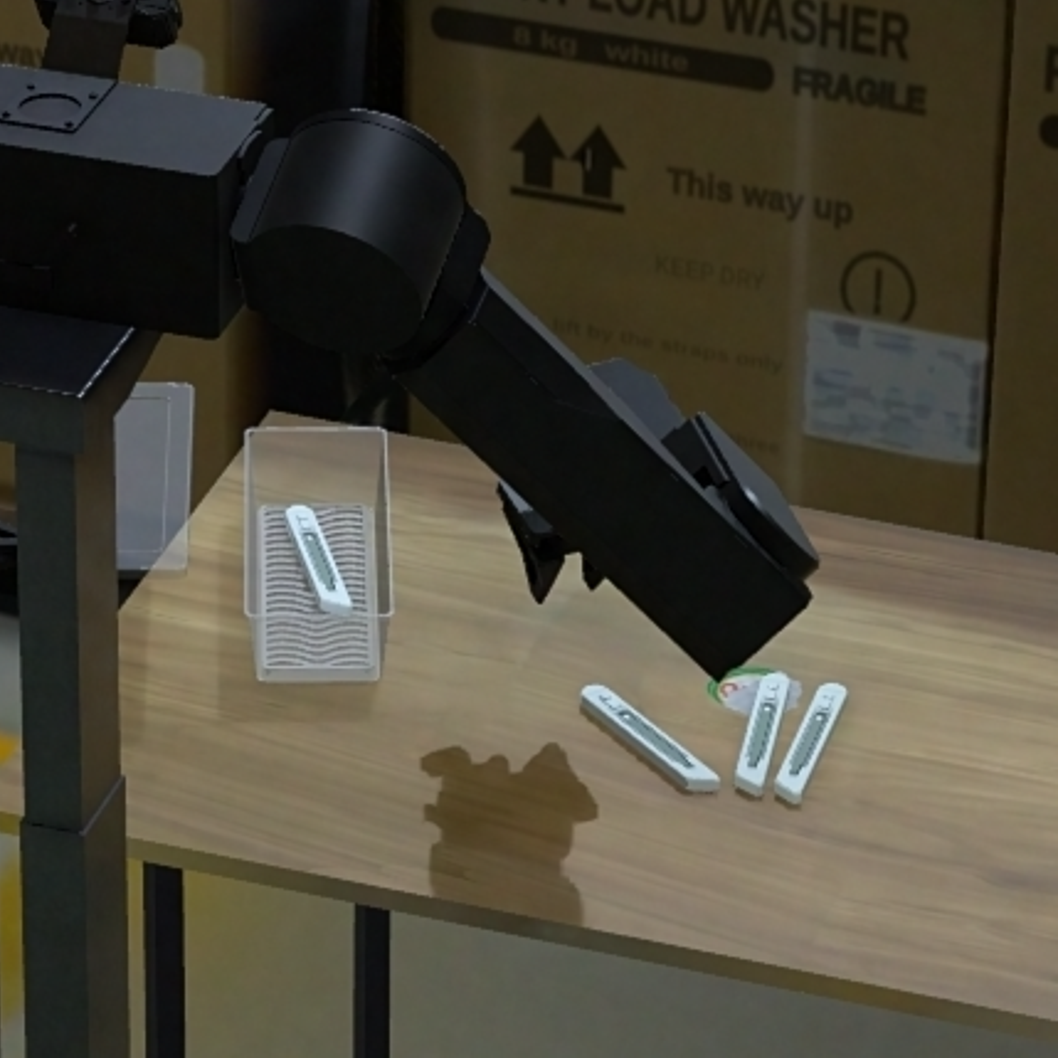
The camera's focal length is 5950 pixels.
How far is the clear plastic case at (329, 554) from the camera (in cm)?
449.3
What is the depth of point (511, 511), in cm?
425.8
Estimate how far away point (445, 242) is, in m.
3.74
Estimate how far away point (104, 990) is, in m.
3.93
